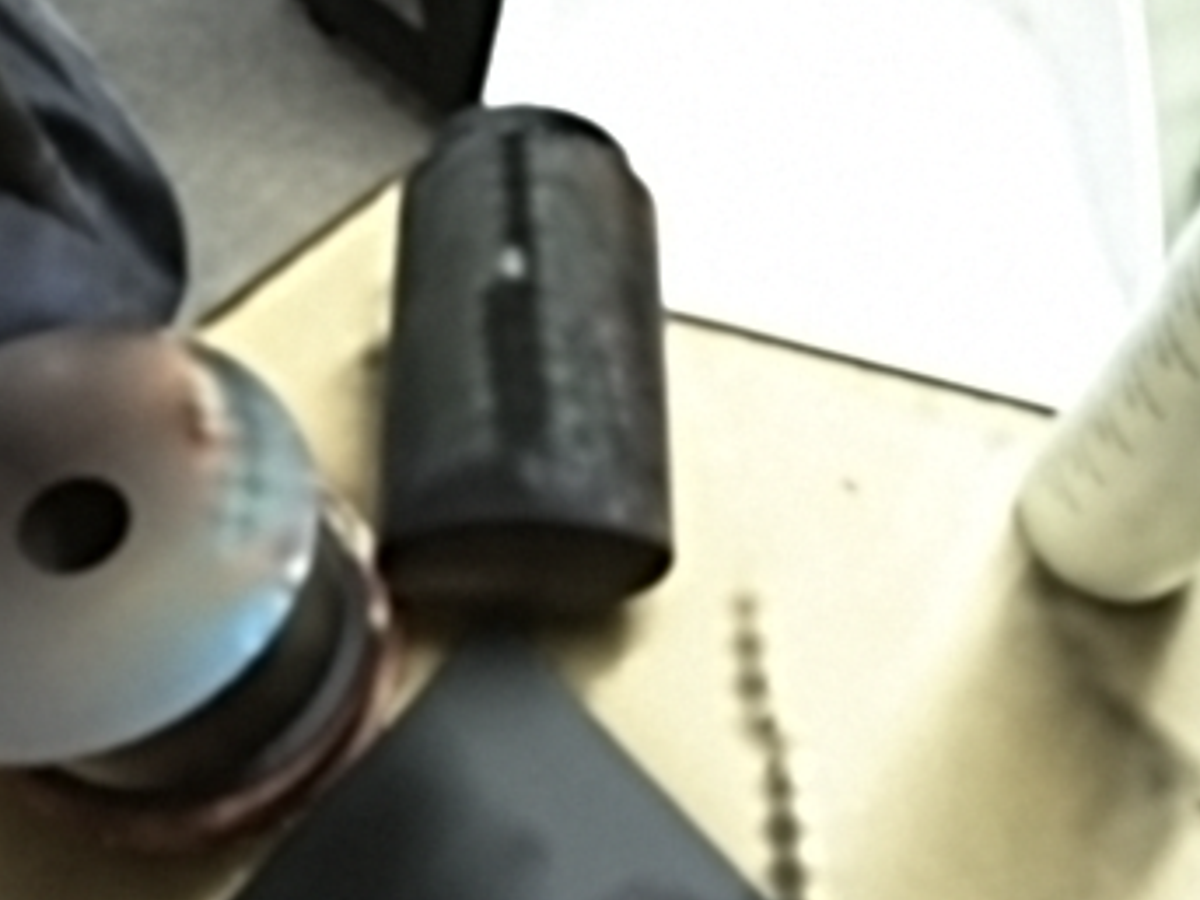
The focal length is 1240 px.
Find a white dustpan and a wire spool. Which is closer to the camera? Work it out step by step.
White dustpan: at (827, 169), depth ≈ 48.2 cm
Wire spool: at (106, 649), depth ≈ 26.5 cm
Comparison: 26.5 < 48.2
Closer to the camera: wire spool
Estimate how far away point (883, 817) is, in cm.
37.7
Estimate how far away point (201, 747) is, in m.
0.303
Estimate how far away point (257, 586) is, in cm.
27.5
